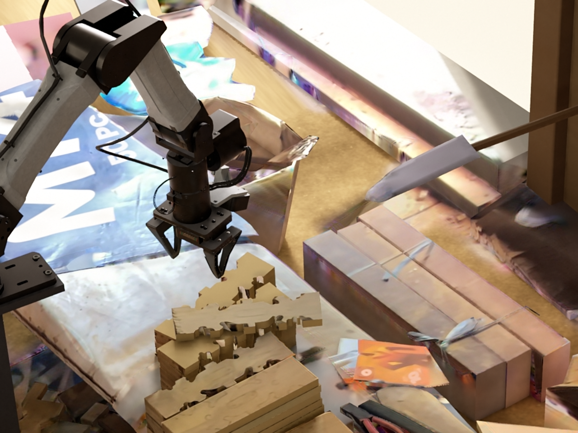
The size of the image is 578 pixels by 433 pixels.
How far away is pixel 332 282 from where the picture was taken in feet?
11.916

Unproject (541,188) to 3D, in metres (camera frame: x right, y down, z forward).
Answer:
(0.473, -0.053, 3.895)

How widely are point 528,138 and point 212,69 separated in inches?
24.43

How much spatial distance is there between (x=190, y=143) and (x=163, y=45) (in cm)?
17.5

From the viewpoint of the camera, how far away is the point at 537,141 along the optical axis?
12.638ft

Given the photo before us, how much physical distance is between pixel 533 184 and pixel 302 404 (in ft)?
3.402

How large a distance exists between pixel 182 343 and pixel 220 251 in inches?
7.01

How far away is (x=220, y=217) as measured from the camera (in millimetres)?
3018

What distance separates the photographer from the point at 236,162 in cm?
370.6

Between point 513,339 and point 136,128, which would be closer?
point 136,128

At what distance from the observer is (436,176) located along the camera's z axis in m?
3.501

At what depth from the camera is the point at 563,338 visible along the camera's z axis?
343.6 cm

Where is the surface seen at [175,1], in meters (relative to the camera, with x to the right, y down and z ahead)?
(-0.233, -0.442, 4.275)

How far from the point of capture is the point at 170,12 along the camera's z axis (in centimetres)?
421.3

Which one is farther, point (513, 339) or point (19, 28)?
point (19, 28)

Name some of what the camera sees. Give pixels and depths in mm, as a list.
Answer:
- notched strip (283, 312): 3138 mm
- orange card (412, 363): 3192 mm
- uncut wooden strip (226, 415): 2979 mm
- notched wooden block (179, 358): 3079 mm

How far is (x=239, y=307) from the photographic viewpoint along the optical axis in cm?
315.1
